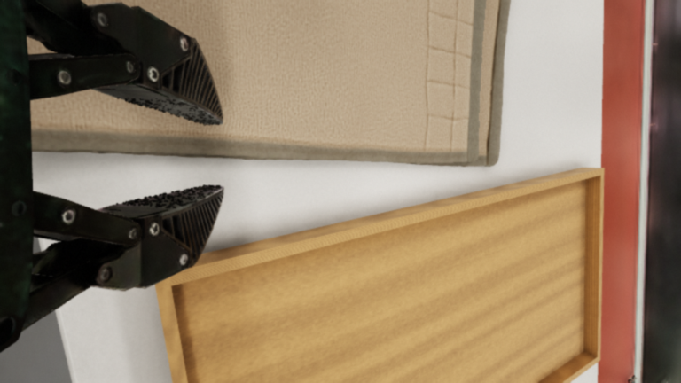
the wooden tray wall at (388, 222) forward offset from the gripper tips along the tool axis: 94 mm
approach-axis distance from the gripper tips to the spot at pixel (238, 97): 36 mm
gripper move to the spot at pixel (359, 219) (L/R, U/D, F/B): Right: 72 mm, then down: 50 mm, then forward: 102 mm
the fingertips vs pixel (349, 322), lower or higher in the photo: Higher
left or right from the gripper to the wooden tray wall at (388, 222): Right
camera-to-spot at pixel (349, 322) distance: 295 mm
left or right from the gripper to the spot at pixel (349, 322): Right
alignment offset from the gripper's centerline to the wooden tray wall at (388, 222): Right: 96 mm, then down: 50 mm
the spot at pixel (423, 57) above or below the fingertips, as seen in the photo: Above
